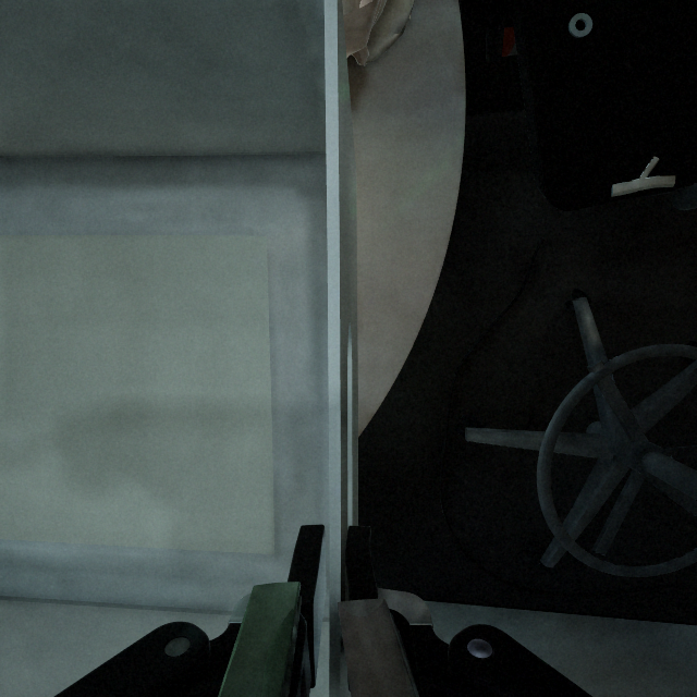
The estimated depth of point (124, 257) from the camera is 25.8 cm.
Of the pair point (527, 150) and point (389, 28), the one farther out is point (527, 150).
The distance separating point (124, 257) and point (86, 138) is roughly 5.9 cm.
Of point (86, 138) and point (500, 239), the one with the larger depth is point (500, 239).
